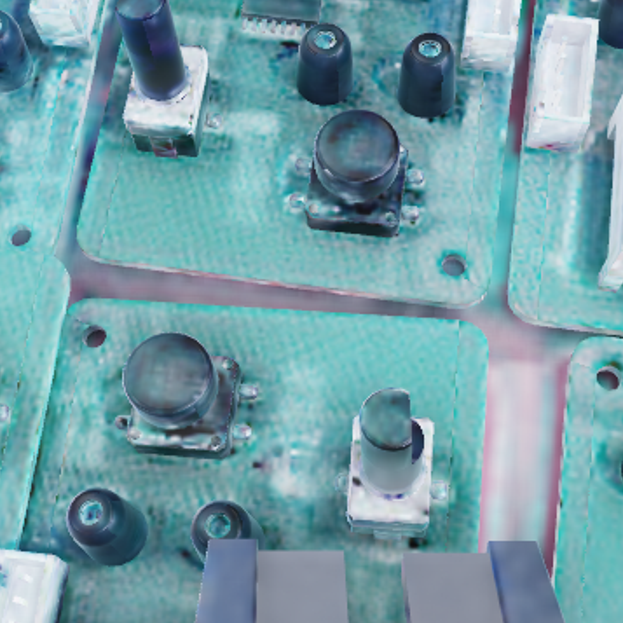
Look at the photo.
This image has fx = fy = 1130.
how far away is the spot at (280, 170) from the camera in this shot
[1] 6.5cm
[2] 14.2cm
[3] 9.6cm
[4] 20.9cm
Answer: [2]
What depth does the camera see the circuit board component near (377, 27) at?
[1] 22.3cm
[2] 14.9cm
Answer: [2]
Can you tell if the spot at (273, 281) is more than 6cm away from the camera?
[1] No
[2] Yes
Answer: [2]
